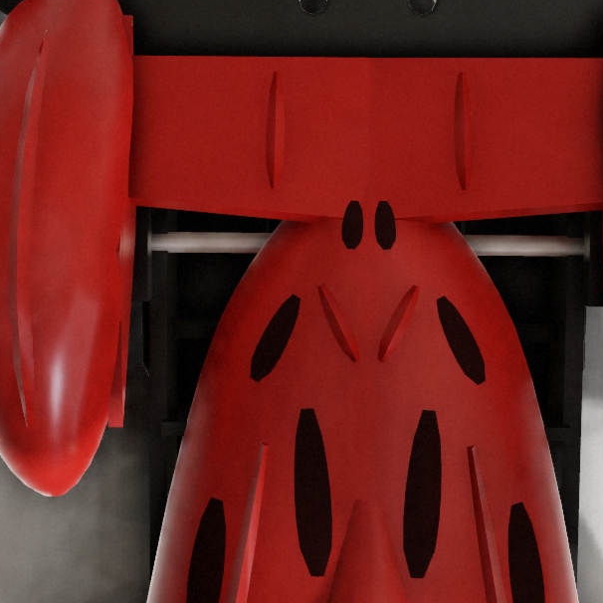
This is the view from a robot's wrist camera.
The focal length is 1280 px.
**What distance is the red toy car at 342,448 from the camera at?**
About 10.5 cm.

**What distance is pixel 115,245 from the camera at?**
About 10.1 cm.

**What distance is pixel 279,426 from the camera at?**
About 10.6 cm.

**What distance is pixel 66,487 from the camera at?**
About 10.7 cm.

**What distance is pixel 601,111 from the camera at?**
About 10.8 cm.

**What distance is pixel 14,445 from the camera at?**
About 10.4 cm.

